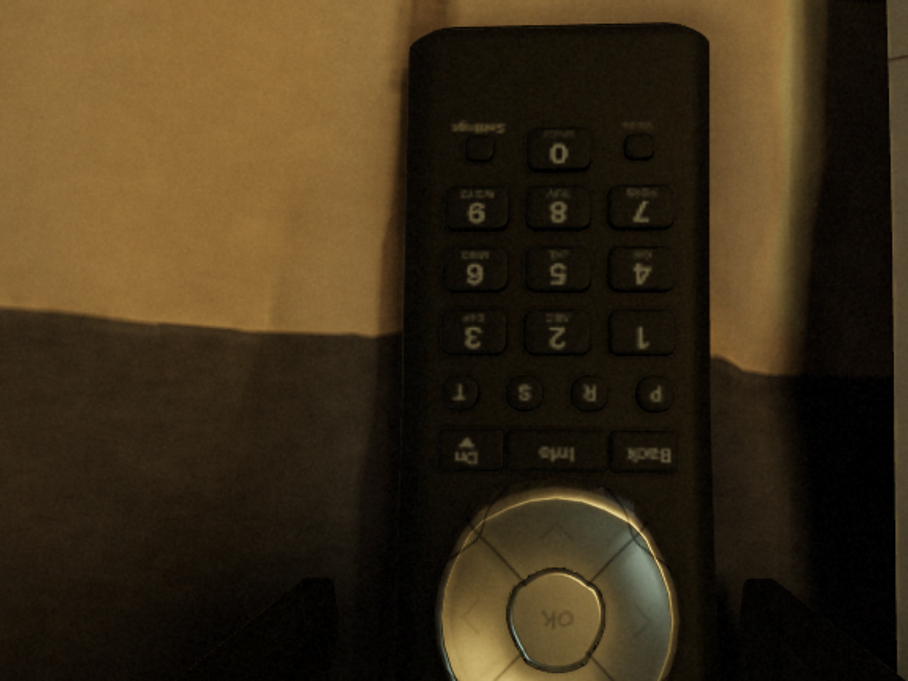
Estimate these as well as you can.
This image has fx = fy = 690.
Is the point at (803, 246) at a distance of less than 4 cm from the tips of the gripper fingers? (yes/no) no
Along the approach axis, how far is the point at (369, 369) ahead of the jaws in centimeters? Answer in a sentence. In the pointing direction, the distance still to close between the jaws and the point at (369, 369) is 2.4 cm.
Find the gripper displacement, left-right and up-down in the camera view, that aligns it with the point at (369, 369). (in centimeters) Answer in a sentence. Getting the TCP in line with the point at (369, 369) takes 2.9 cm to the left and 3.0 cm up.
Tell me the sideways offset of the point at (16, 208) relative to the end effector. (in centimeters) Answer in a sentence. The left/right gap between the gripper fingers and the point at (16, 208) measures 7.8 cm to the left.
From the camera, how far is the point at (16, 208) in centimeters? Answer in a sentence. The distance from the camera to the point at (16, 208) comes out to 10.4 cm.
